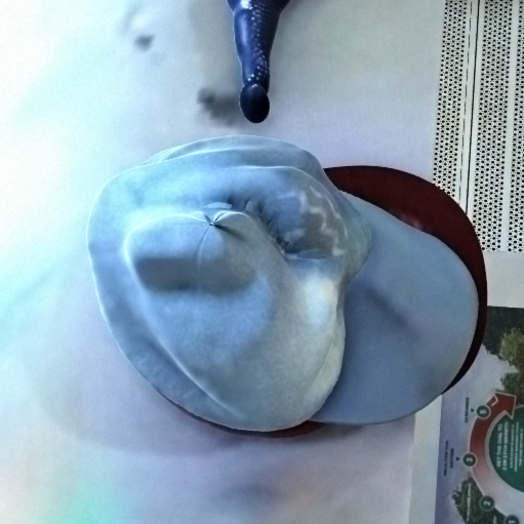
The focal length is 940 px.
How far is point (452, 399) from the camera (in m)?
0.810
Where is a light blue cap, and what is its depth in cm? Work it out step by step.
Pixel: (358, 287)
Opposite edges: (104, 184), (429, 403)
Size in the image = √((429 - 104)² + (403 - 184)²) = 392 px
Real size ≈ 25.1 cm
Depth = focal length × real size / size in the image = 940 × 25.1 / 392 = 60.2 cm
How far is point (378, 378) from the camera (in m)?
0.606
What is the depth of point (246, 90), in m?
0.690
